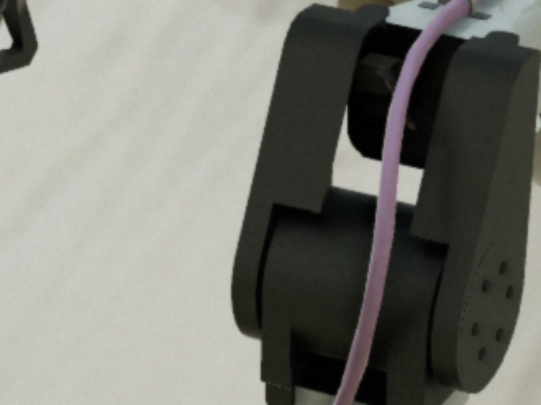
Query: What distance is the spot at (x=410, y=243) from the camera at?
Result: roughly 1.10m
Query: Compute the depth of the spot at (x=156, y=128) in camera coordinates.
Result: roughly 1.71m
Query: Out of the spot at (x=535, y=336) and the spot at (x=331, y=218), which one is the farther away?
Result: the spot at (x=535, y=336)
Query: What depth does the camera see the spot at (x=223, y=51) at?
Result: roughly 1.73m
